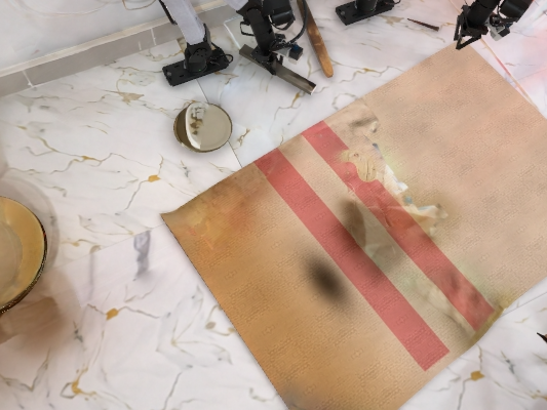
closest to cam between point (x=229, y=275) and the dark bar at pixel (x=283, y=75)?
Answer: point (x=229, y=275)
what is distance of the brown wooden handle at pixel (x=313, y=40) to the camera
Answer in feet.
Answer: 5
Compute the depth of the shallow round dish at pixel (x=208, y=126) in camera coordinates. Answer in feet.
Answer: 5
how far the dark bar at pixel (x=283, y=75) from point (x=313, y=299)
Answer in feet.
Answer: 2
2.1 feet — is point (x=250, y=196) closer than that to the camera? Reply YES or NO.
Answer: NO
Can you tell if point (x=313, y=299) is closer to the camera than point (x=424, y=144)? Reply YES or NO.
Answer: YES
Point (x=187, y=113): less than 9 feet from camera? Reply YES or NO.
Answer: YES
Say the depth of point (x=502, y=210). Answer in feet.
Answer: 5
